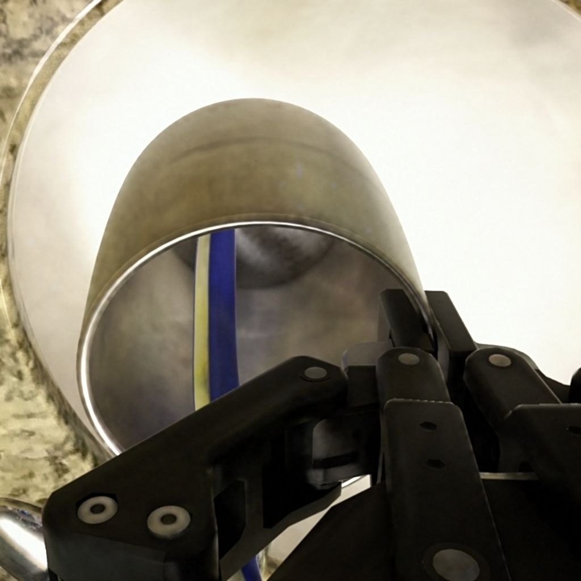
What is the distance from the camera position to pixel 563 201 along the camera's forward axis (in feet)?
1.362

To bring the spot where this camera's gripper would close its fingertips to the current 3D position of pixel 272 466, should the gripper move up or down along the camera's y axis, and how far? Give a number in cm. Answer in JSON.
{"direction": "down", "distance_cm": 2.6}

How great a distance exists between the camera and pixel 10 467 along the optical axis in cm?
36.3

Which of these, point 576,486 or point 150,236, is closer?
point 576,486

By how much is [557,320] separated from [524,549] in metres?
0.414

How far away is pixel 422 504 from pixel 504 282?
41.1cm

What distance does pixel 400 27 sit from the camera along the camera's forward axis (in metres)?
0.358

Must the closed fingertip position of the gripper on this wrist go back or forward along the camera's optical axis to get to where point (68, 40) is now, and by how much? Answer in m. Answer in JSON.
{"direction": "forward", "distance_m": 0.093}

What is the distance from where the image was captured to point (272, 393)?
0.113m

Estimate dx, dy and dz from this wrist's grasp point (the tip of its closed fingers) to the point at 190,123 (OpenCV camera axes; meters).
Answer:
(-0.058, -0.053, 0.006)

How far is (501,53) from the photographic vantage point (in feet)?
1.174

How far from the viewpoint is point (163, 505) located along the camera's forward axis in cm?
8.6

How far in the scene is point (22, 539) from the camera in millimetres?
369

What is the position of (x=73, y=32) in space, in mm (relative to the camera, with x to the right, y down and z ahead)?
(-87, -103, 262)

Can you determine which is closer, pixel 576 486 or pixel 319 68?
pixel 576 486

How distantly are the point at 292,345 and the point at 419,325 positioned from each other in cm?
8.6

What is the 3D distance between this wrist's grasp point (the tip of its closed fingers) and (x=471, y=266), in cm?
31.2

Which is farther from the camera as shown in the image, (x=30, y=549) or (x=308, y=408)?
(x=30, y=549)

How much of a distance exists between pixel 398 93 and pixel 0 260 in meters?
0.241

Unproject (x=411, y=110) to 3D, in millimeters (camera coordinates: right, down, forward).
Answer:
(74, -110, 401)

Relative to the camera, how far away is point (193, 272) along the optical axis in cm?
24.2

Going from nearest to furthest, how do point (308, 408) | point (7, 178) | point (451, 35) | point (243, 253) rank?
point (308, 408), point (243, 253), point (7, 178), point (451, 35)

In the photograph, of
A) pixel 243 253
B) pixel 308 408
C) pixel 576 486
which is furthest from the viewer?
pixel 243 253

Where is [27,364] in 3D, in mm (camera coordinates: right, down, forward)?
(-134, 38, 335)

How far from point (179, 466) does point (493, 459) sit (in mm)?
64

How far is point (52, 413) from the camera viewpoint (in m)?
0.350

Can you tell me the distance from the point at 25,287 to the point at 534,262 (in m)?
0.327
